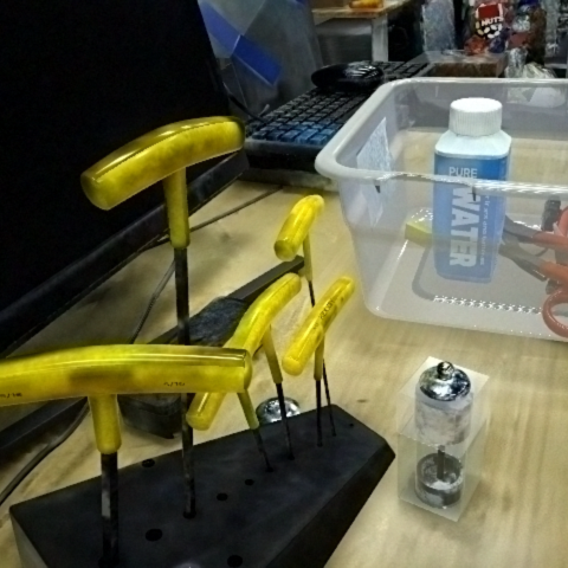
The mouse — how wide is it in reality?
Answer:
Around 1.6 inches.
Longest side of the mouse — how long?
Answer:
Around 4.1 inches.
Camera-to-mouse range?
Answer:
Around 34.0 inches.
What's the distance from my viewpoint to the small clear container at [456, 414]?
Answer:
Around 12.2 inches.
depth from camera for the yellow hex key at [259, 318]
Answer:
Around 12.0 inches.
